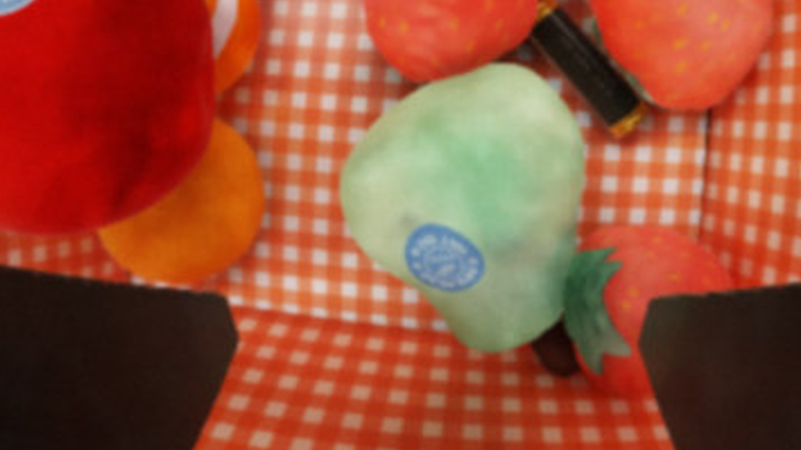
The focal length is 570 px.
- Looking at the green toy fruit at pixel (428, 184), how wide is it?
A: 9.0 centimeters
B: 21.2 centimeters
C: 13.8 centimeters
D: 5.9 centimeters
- D
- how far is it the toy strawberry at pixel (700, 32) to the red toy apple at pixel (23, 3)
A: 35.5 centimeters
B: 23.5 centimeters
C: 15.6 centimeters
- C
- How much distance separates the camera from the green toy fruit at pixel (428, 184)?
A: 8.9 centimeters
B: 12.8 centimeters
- B
